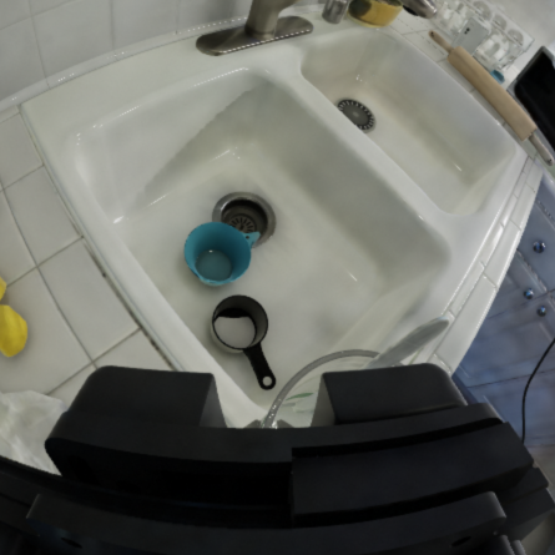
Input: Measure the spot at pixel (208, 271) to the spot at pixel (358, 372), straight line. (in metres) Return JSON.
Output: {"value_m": 0.498}
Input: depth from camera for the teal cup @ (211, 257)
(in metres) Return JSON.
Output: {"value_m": 0.540}
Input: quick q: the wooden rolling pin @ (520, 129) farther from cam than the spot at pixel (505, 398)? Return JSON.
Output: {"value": false}
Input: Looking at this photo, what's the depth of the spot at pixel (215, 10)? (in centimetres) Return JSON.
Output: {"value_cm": 43.8}
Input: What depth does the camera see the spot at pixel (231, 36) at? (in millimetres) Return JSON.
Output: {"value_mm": 453}
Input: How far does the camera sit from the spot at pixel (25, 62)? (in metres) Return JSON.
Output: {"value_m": 0.290}
